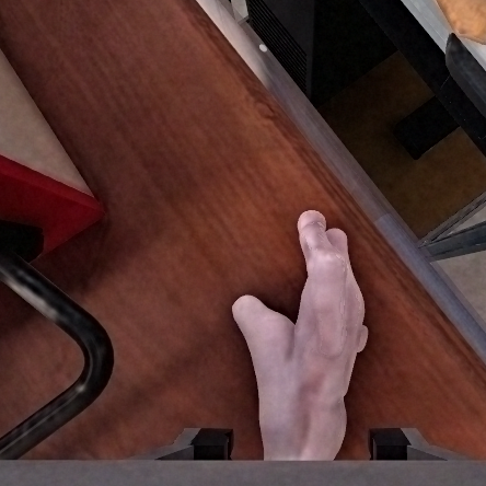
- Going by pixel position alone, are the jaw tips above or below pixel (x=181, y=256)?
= Below.
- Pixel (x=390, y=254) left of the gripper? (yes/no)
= No.
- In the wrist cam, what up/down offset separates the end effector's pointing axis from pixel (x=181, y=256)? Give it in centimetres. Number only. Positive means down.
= -6.2
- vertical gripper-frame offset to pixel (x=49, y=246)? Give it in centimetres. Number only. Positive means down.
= -6.6
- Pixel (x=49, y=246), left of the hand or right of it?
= left
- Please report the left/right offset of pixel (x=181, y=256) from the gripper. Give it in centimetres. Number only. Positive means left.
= 4.7
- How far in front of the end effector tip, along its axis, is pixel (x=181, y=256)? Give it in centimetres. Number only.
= 2.8
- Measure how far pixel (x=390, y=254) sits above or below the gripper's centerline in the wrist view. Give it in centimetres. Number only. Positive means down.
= -6.3
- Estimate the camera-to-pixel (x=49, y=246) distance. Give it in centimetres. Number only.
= 16.8
